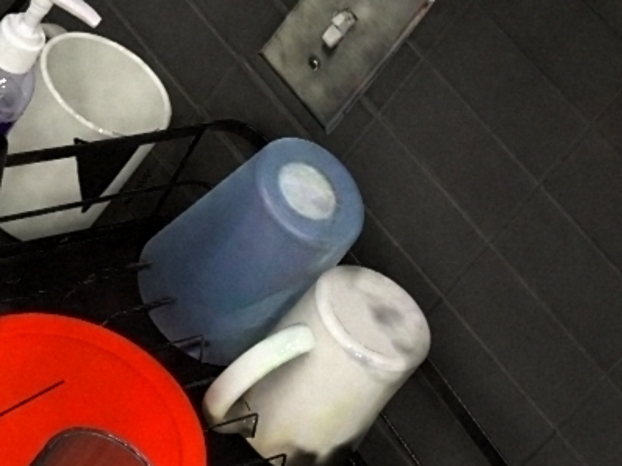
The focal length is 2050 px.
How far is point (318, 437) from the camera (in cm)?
112.4
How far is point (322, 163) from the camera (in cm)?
114.3
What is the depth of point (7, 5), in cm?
136.3
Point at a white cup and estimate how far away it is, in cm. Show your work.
Location: (372, 330)
Edge pixels: (257, 451), (388, 278)
Apparent size = sqrt((388 - 257)**2 + (451 - 278)**2) = 217 px
Physical size ~ 12.1 cm
Depth = focal length * physical size / apparent size = 2050 * 12.1 / 217 = 114.3 cm
